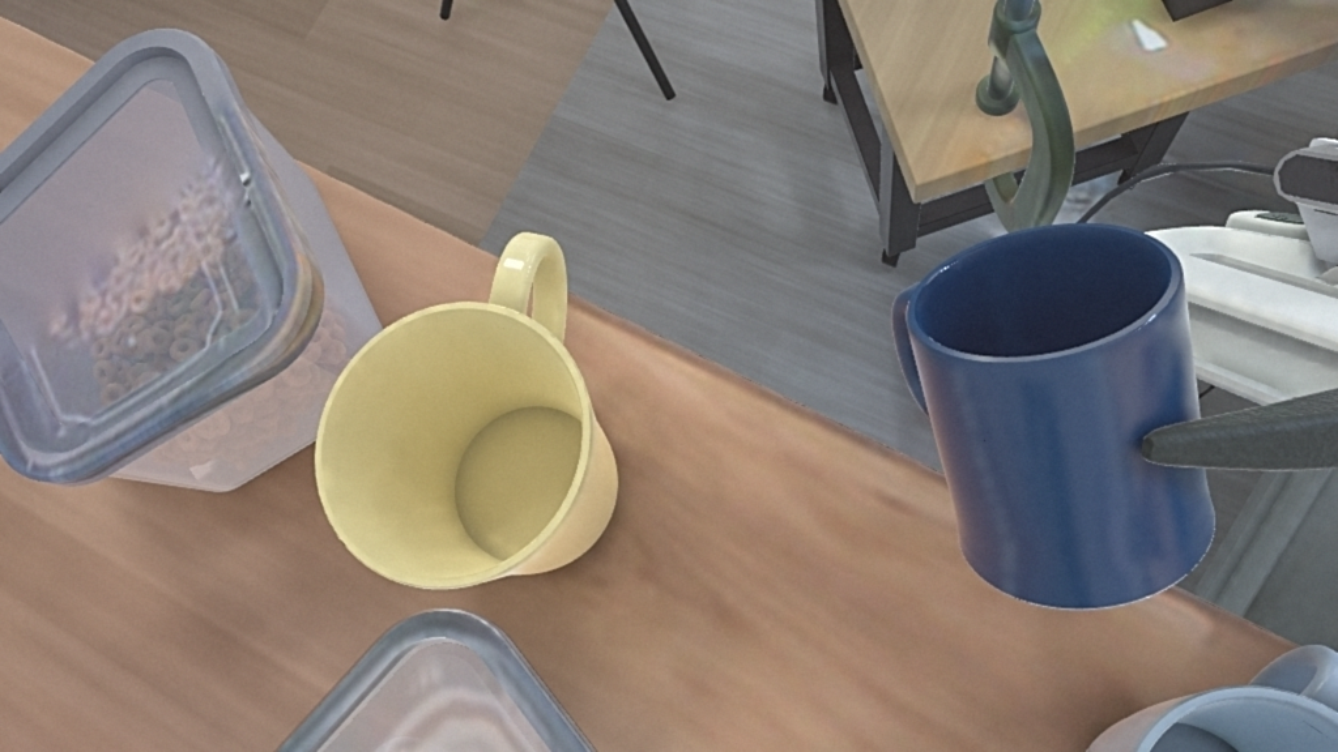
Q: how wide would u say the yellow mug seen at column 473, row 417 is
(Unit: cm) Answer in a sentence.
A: That'd be about 10.9 cm.
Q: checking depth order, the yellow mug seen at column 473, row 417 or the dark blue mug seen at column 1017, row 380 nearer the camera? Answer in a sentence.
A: The closer one is the dark blue mug.
